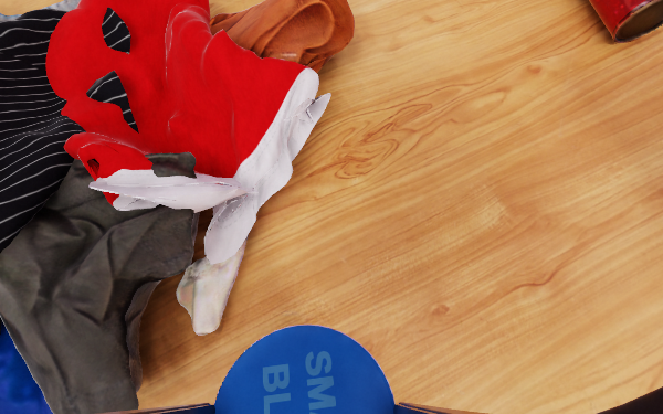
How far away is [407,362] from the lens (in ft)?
0.61

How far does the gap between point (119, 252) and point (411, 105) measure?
0.626 ft

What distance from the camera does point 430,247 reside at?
20.7 cm

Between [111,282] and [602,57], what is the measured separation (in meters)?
0.33

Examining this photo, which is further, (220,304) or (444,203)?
(444,203)

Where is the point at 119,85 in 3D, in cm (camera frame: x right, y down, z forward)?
(-11.9, -6.9, 20.4)

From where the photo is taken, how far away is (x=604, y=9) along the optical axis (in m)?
0.25

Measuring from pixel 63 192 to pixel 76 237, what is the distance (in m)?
0.02

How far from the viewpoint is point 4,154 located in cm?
16.3

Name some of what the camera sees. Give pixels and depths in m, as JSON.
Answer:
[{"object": "dark grey cloth", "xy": [103, 262], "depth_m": 0.152}, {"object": "red garment", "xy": [161, 2], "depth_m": 0.229}]

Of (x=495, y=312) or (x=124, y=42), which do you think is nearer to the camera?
(x=495, y=312)

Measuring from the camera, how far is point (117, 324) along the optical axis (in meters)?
0.15

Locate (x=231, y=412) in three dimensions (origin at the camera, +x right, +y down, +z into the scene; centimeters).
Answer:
(-2.6, 5.3, 9.3)

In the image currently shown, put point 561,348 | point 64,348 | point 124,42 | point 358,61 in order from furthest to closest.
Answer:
point 358,61
point 124,42
point 561,348
point 64,348

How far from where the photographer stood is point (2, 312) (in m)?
0.15

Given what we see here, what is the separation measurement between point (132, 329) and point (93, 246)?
0.05m

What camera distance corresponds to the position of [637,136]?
232 mm

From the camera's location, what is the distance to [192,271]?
0.20 metres
